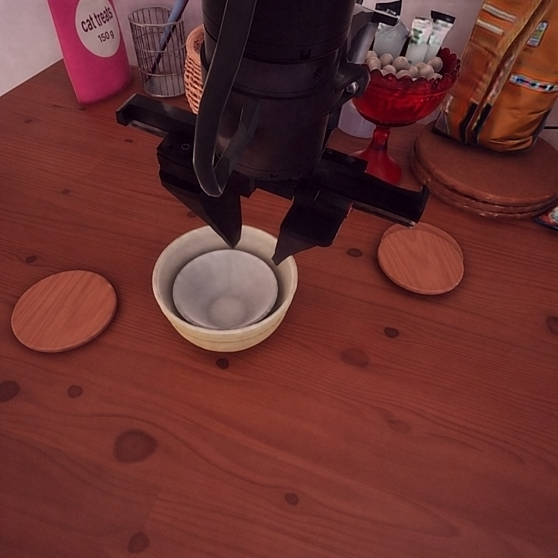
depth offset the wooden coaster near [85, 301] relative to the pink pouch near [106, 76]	-9 inches
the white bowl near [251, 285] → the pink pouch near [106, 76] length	18 inches
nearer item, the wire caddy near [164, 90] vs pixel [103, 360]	pixel [103, 360]
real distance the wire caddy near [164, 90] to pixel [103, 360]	19 inches
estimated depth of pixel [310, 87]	6 inches
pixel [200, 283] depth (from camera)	14 inches
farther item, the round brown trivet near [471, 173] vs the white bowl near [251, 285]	the round brown trivet
